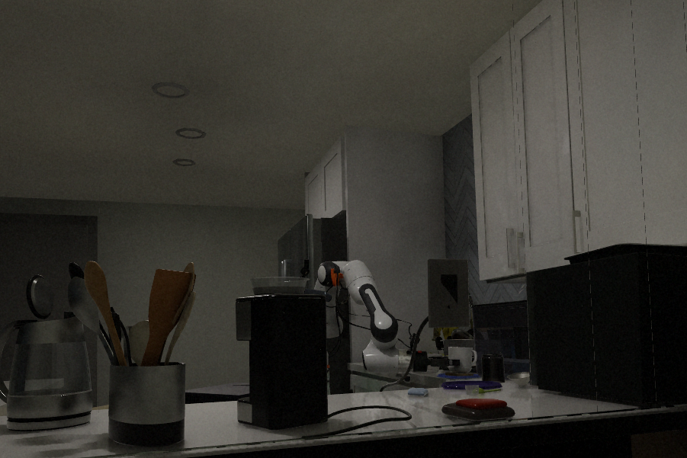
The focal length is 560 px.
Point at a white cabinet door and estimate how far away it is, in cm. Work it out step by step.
Pixel: (487, 149)
Edge pixels: (489, 48), (501, 277)
Apparent span = √((501 - 489)² + (277 - 48)²) = 229 px
Real span ≈ 92.2 cm
Depth = focal length · real span / apparent span = 560 · 92.2 / 229 = 225.5 cm
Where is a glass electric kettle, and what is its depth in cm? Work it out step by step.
Pixel: (64, 379)
Edge pixels: (31, 320), (46, 419)
Apparent span = √((46 - 31)² + (419 - 320)²) = 100 px
Real span ≈ 20.0 cm
Depth = focal length · real span / apparent span = 560 · 20.0 / 100 = 112.0 cm
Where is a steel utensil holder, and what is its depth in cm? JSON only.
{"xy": [156, 408], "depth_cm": 90.6}
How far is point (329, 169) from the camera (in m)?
3.474
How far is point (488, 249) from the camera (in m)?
2.265
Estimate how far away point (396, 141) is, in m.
3.253
